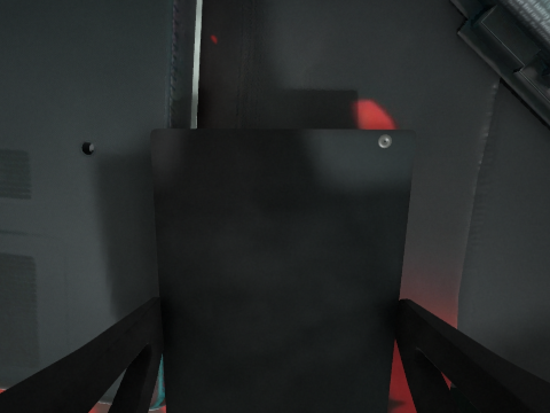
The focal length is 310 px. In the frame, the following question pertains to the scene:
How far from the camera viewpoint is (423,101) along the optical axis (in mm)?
143

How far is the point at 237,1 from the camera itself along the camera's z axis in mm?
134

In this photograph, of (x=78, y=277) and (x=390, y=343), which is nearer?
(x=390, y=343)

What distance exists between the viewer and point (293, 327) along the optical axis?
0.104 metres

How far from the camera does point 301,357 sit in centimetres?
10.7

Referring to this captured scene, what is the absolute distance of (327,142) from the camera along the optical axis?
0.306 ft

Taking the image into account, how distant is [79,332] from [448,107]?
0.194 m

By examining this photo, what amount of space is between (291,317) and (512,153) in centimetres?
12.7

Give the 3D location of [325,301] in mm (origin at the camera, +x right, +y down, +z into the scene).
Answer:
(16, 31, 103)

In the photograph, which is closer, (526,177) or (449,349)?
(449,349)

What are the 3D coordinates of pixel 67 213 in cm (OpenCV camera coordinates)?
(-8.9, 0.3, 12.5)

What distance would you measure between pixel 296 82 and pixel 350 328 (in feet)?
0.340

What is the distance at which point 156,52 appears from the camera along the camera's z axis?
0.115 meters

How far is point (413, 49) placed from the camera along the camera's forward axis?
13.9cm

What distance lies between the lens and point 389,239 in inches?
3.95

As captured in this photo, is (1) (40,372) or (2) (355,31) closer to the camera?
(1) (40,372)

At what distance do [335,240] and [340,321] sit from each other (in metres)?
0.028
